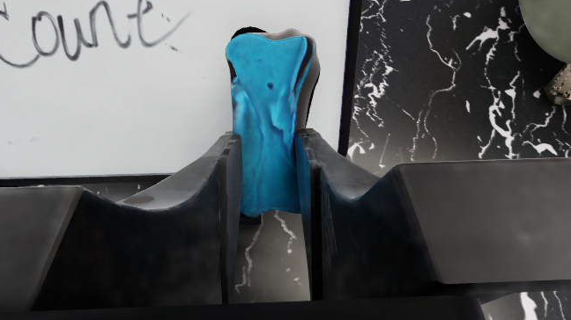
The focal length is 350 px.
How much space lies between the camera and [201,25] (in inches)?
6.64

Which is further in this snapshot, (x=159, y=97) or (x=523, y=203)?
(x=159, y=97)

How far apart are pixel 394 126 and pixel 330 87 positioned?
9.9 centimetres

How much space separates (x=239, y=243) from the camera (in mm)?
230

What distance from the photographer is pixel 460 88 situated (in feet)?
0.93

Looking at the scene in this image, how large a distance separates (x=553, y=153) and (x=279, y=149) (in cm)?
23.5

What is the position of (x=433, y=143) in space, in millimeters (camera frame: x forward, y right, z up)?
(262, 110, 12)

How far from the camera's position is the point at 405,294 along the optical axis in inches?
1.52

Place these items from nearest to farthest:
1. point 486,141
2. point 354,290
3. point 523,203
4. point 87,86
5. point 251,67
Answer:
point 523,203, point 354,290, point 251,67, point 87,86, point 486,141

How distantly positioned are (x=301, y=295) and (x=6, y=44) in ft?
0.68

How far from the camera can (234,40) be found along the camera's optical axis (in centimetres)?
12.4

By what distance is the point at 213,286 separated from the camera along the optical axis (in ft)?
0.33

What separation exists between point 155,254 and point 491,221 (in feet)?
0.15

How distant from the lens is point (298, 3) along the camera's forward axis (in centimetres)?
16.4

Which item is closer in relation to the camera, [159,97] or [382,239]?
[382,239]

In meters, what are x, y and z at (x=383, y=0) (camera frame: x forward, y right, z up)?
(0.315, 0.088, 0.143)

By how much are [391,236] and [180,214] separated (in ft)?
0.14

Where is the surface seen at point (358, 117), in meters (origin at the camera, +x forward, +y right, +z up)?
(0.269, 0.055, 0.032)

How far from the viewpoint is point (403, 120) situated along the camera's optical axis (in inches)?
10.60

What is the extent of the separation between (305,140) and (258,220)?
0.12 metres

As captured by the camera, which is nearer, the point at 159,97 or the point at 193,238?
the point at 193,238

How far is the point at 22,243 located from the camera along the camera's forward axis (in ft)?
0.11

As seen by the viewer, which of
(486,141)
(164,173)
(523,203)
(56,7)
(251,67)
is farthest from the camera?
(486,141)
